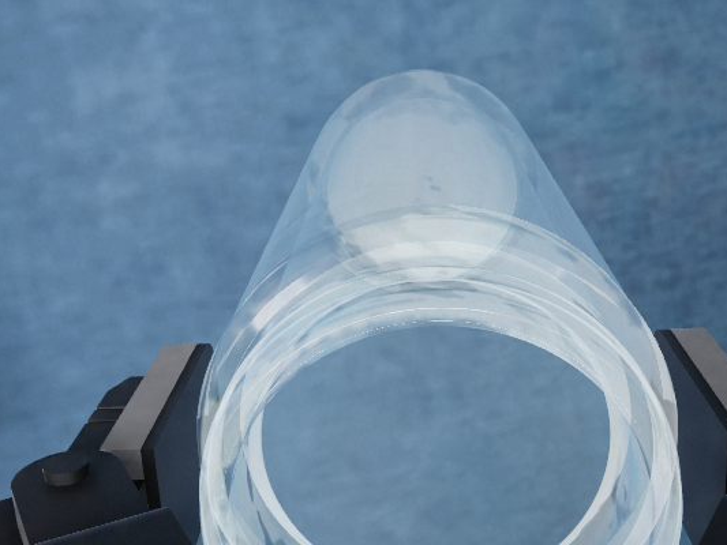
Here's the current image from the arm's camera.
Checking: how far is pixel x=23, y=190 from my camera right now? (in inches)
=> 12.6 inches
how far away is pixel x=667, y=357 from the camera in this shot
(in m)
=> 0.141 metres
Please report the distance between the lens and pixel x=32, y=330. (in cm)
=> 33.5 centimetres
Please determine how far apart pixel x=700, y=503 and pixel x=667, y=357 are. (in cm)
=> 2.3 centimetres
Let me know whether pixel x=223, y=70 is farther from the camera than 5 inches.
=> Yep
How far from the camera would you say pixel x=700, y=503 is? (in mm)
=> 126 millimetres
